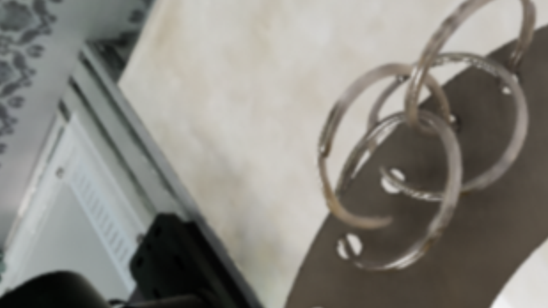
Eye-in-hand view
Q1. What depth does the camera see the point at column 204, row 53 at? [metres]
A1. 0.486 metres or so.

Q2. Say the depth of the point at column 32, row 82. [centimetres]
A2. Approximately 61.4 centimetres.

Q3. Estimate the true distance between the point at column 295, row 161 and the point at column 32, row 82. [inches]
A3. Estimated: 12.7 inches.

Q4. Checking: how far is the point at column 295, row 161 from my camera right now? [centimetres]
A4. Approximately 41.4 centimetres.

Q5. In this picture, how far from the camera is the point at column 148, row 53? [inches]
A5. 21.3 inches.

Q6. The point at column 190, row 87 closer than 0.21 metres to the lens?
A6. No

